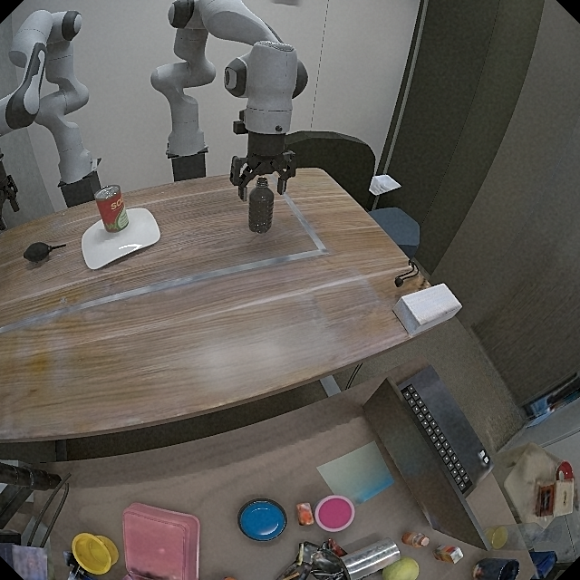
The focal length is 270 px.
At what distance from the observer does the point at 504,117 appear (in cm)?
97.9

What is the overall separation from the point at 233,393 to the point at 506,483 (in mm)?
1014

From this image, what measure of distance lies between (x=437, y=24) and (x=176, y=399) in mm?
2396

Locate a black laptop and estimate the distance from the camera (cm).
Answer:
(432,435), 47.7 cm

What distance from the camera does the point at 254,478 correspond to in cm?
41.8

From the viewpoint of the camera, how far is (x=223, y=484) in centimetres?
40.2

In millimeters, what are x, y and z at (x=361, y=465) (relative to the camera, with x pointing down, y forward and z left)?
(349, 449, -142)

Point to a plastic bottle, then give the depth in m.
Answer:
(263,193), 0.567 m

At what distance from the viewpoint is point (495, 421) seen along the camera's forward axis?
1184mm

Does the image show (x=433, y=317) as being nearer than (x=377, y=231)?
Yes

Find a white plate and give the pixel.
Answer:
(107, 247)

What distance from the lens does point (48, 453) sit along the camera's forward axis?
738 millimetres

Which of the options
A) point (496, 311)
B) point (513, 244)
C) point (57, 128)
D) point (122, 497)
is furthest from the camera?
point (496, 311)

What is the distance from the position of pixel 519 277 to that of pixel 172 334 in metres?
1.71

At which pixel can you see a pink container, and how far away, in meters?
(168,547), 0.263 meters

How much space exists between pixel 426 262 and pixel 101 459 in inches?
86.74

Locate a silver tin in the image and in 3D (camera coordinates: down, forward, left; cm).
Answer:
(386, 552), at (45.3, 29.0, -16.7)

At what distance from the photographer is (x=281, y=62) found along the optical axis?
0.34 m

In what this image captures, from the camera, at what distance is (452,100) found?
1240mm

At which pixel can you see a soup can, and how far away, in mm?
(104,198), 484 mm

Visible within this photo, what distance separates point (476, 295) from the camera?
150.8 cm

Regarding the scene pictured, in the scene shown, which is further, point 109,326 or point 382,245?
point 382,245

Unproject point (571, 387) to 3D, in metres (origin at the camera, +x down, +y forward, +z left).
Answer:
(0.547, 0.855, -1.579)
